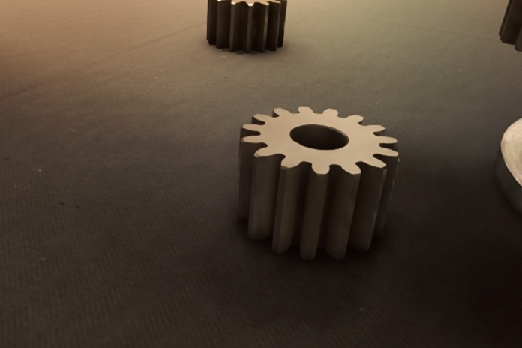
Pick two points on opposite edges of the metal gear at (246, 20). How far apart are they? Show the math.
True size ≈ 4.1 cm
Opposite edges: (207, 18), (284, 22)
Apparent size = √((284 − 207)² + (22 − 18)²) = 77 px
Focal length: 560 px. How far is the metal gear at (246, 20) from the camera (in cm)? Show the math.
Depth = focal length × true size / apparent size = 560 × 4.1 / 77 = 29.8 cm
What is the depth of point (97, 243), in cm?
14.5
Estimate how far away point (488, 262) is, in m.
0.15
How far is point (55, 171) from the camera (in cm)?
17.6
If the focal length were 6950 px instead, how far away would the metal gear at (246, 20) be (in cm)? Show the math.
Depth = focal length × true size / apparent size = 6950 × 4.1 / 77 = 370.1 cm
